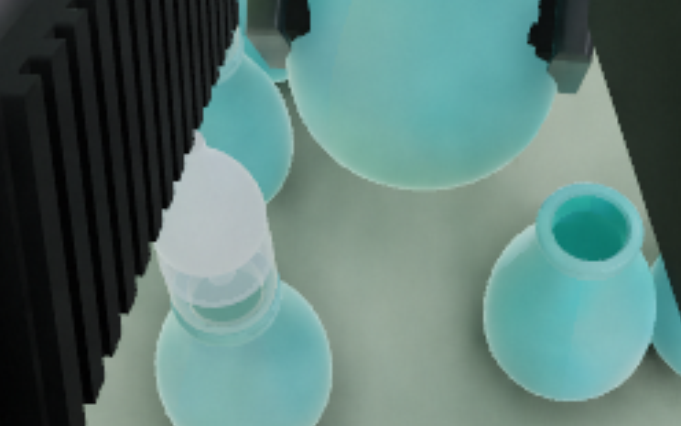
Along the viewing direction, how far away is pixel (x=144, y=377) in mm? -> 279 mm
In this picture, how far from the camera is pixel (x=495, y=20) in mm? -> 139 mm
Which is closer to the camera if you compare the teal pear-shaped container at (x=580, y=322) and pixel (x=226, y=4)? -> Pixel (x=226, y=4)
